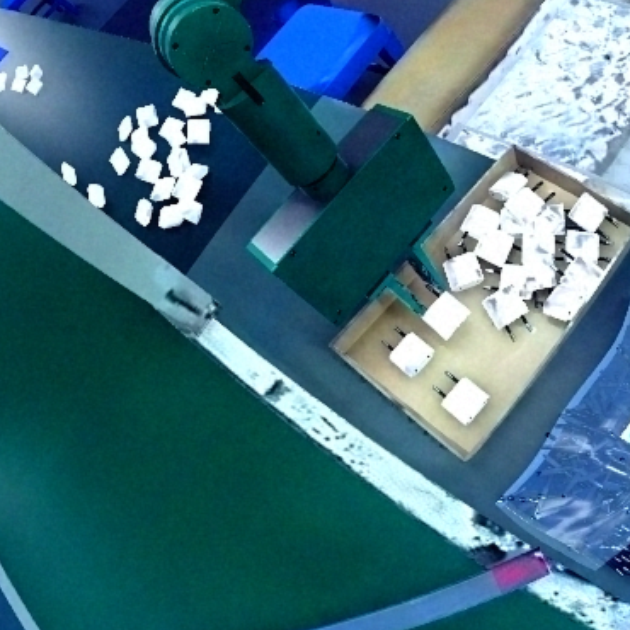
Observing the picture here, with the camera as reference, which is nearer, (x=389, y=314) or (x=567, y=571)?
(x=567, y=571)

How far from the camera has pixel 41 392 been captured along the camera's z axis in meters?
0.753

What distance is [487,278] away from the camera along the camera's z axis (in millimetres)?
532

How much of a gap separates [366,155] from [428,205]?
7.6cm

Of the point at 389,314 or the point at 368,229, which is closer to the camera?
the point at 368,229

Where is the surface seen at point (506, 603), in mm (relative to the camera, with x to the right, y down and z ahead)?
(165, 269, 423)

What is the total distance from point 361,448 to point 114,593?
377mm

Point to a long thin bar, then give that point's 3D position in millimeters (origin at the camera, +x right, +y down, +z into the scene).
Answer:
[435, 600], at (101, 260, 432)

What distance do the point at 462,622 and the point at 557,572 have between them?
98 millimetres

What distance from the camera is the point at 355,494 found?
0.517 meters

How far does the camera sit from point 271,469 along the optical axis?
0.563 metres

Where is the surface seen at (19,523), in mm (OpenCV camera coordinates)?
(-444, 323, 691)

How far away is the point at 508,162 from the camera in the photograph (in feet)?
1.789

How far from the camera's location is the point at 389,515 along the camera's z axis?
497mm

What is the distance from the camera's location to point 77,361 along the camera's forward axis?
739mm

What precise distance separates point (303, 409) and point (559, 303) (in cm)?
28.0

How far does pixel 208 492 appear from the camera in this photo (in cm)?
58.4

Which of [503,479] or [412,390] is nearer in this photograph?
[503,479]
